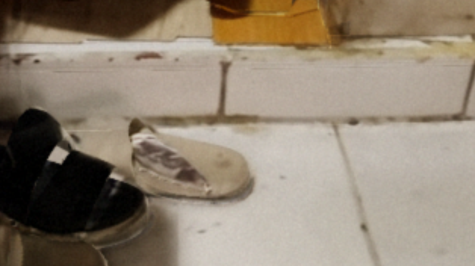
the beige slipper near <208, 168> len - 137 millimetres
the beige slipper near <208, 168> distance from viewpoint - 1119 millimetres
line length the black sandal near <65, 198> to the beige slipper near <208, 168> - 182 millimetres
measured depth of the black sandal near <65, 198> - 1010 millimetres
